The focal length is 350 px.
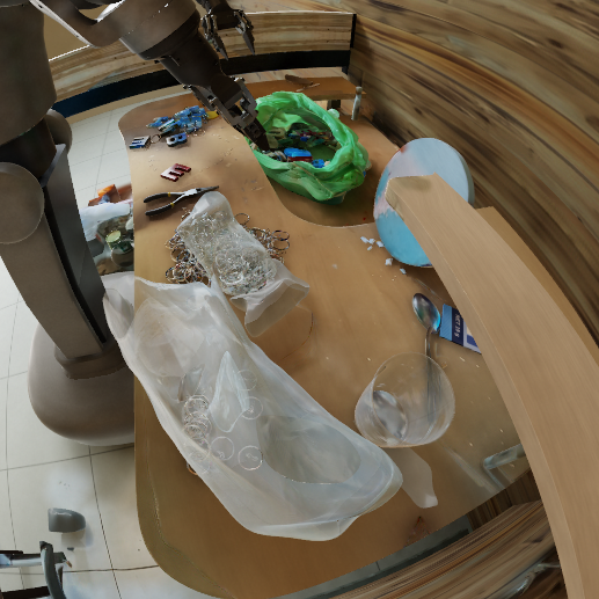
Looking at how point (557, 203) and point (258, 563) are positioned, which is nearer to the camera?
point (258, 563)

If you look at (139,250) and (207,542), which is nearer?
(207,542)

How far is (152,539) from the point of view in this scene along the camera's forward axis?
25.0cm

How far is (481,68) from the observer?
50.7 centimetres

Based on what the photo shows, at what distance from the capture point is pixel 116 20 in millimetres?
188

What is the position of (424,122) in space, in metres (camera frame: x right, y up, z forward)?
(0.300, 0.425, 0.717)

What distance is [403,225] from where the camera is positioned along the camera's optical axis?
0.442 metres

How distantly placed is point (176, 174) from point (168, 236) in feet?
0.530

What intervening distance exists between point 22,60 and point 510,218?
33.30 inches

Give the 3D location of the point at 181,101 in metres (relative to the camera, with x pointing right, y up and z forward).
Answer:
(-0.309, 0.538, 0.788)

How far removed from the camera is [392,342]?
15.43 inches

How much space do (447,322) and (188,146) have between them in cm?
57.9

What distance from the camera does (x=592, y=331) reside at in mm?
436

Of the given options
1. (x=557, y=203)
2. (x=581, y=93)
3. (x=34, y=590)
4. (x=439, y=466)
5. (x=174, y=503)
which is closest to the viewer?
(x=174, y=503)

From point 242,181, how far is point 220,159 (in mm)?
91

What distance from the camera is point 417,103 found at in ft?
2.340

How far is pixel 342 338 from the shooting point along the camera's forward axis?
392 mm

